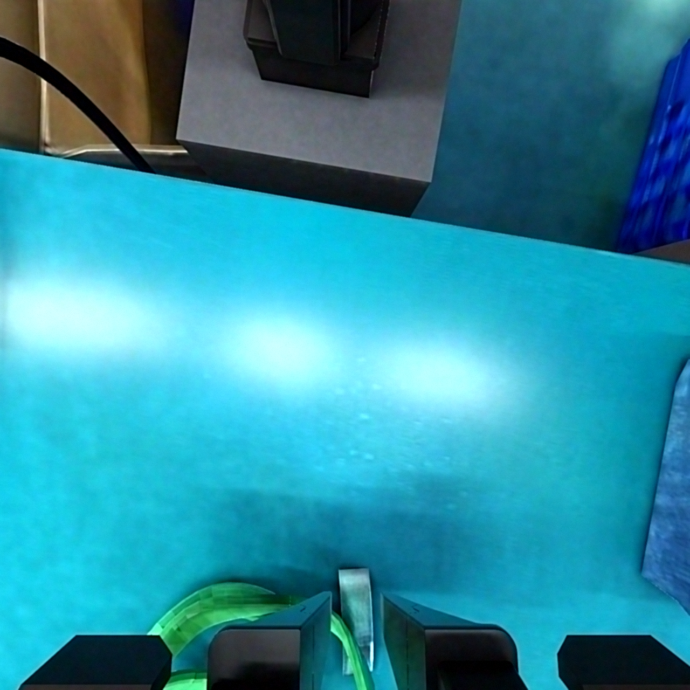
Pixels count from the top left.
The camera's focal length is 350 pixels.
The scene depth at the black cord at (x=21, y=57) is 0.22 m.
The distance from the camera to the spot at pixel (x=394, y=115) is 0.19 m.
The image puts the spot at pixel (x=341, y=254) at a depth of 0.19 m.
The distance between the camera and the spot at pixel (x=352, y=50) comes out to 0.16 m.
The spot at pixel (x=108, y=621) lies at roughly 0.20 m from the camera.
